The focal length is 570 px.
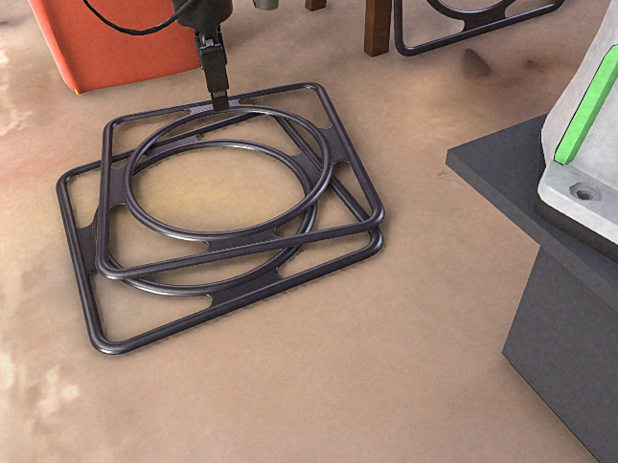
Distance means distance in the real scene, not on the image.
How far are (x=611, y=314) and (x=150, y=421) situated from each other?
1.184 ft

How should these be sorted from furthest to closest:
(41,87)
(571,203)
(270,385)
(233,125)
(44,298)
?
(41,87) > (233,125) > (44,298) > (270,385) > (571,203)

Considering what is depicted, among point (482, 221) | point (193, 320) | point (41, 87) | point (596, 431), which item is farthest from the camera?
point (41, 87)

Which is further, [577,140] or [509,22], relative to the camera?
[509,22]

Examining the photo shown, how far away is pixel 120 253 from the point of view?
2.060 ft

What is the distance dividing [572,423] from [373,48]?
2.050ft

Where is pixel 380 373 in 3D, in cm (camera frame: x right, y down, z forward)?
(6.2, 12.5, 51.0)

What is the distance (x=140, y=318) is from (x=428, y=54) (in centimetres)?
61.2

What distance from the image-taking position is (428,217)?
2.120 ft

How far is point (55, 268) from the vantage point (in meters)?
0.62

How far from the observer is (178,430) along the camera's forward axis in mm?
476

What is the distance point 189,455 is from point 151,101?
56.8 centimetres

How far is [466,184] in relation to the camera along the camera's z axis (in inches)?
26.87

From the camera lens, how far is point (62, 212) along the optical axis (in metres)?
0.67

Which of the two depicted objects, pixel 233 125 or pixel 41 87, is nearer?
pixel 233 125

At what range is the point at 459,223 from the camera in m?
0.64

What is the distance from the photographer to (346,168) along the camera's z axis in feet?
2.34

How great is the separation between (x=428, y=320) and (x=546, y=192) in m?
0.24

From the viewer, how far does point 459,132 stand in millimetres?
754

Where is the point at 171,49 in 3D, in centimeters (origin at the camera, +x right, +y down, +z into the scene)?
(-21.8, -28.8, 87.5)

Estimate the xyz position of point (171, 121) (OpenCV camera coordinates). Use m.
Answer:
(-0.193, -0.155, 0.783)

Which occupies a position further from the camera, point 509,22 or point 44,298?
point 509,22

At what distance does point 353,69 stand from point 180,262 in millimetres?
454
